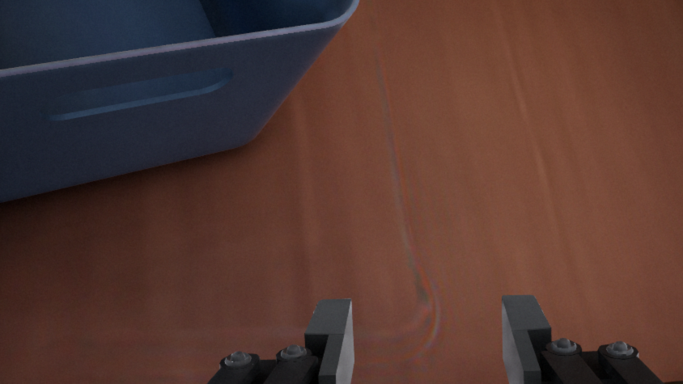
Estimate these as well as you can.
### Project the fingertip-to-point at (x=635, y=280) vector onto the approach axis: how long is it?
[A] 4.8 inches
[B] 9.7 inches
[B] 9.7 inches

### Compute the lateral displacement of the point at (x=635, y=280) from the center of the fingertips.
[A] left 4.6 inches
[B] right 4.6 inches
[B] right 4.6 inches

### Compute the distance along the gripper's forward axis from the finger tips to the point at (x=260, y=238).
[A] 4.2 inches
[B] 2.6 inches
[C] 6.8 inches
[C] 6.8 inches

### Looking down from my wrist, is the point at (x=260, y=238) off to my left?
[A] Yes
[B] No
[A] Yes

